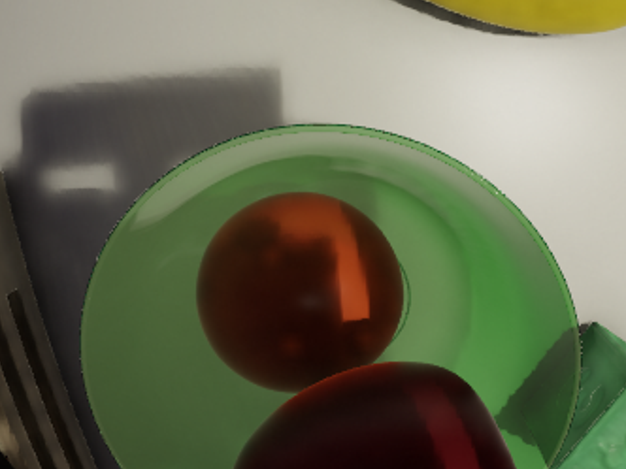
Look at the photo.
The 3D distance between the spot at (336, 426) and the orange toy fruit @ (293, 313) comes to 57 millimeters.
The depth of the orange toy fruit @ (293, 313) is 182 millimeters.
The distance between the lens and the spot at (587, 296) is 249 millimeters.
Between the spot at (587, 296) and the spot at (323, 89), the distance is 143 millimeters.
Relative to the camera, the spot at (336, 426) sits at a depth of 130 millimeters.
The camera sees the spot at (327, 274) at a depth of 184 millimeters.
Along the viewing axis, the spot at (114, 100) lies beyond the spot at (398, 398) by 115 millimeters.
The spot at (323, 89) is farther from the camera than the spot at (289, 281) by 57 millimeters.
